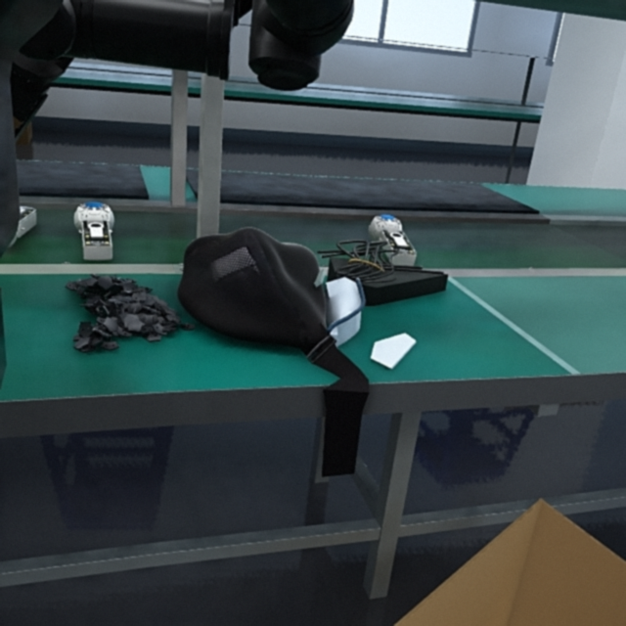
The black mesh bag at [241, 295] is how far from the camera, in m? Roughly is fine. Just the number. 0.81
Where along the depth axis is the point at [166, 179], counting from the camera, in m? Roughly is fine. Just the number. 1.57
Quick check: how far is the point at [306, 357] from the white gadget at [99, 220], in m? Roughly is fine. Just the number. 0.52
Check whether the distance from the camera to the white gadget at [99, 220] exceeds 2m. No
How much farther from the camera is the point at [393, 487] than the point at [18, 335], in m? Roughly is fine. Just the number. 0.53
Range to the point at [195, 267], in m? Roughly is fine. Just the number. 0.89
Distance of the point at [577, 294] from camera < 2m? Yes
